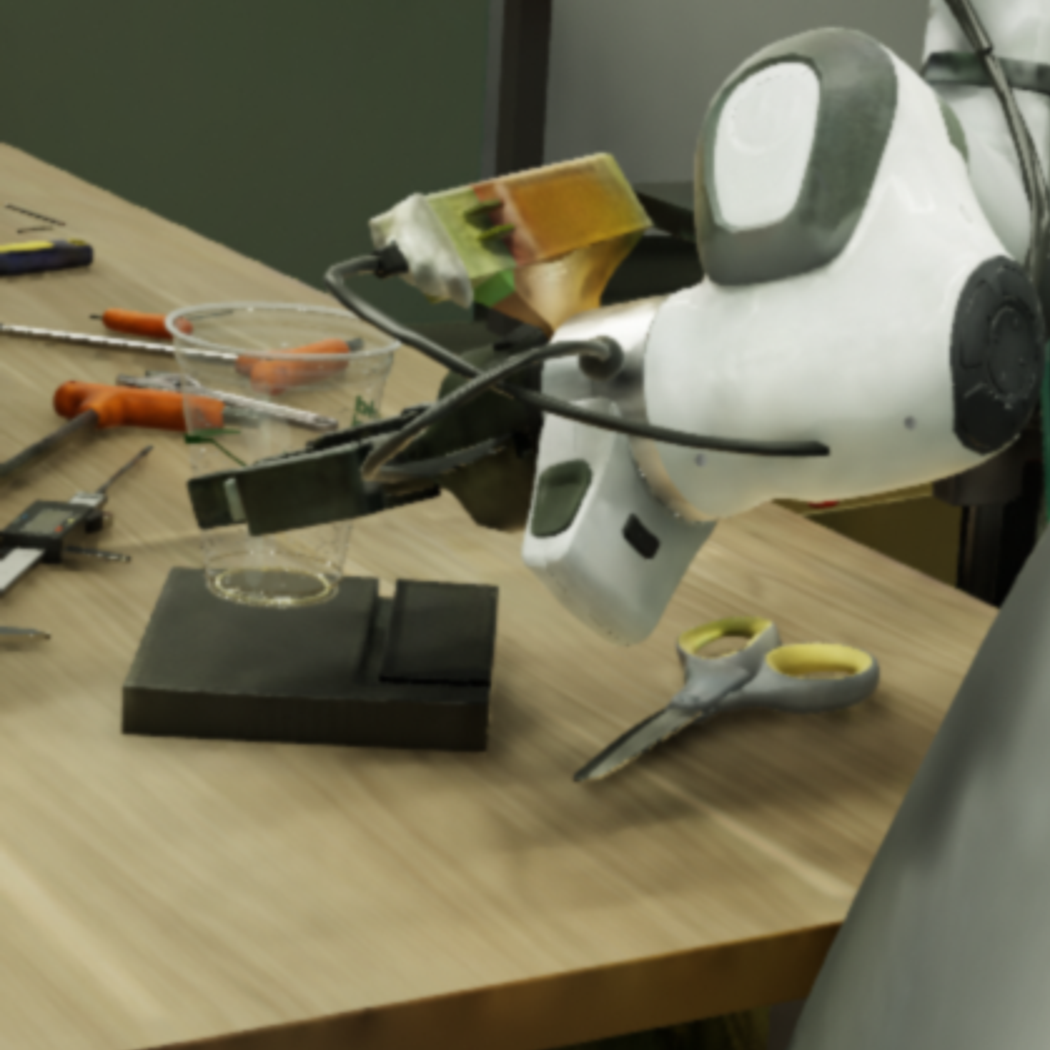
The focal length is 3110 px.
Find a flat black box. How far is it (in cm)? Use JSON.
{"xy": [414, 700], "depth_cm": 125.5}
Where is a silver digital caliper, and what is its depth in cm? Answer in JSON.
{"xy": [48, 527], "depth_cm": 147.8}
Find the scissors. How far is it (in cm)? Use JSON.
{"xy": [730, 682], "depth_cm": 134.0}
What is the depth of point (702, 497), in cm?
115.9
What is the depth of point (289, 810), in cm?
118.7
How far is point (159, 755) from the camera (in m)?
1.233
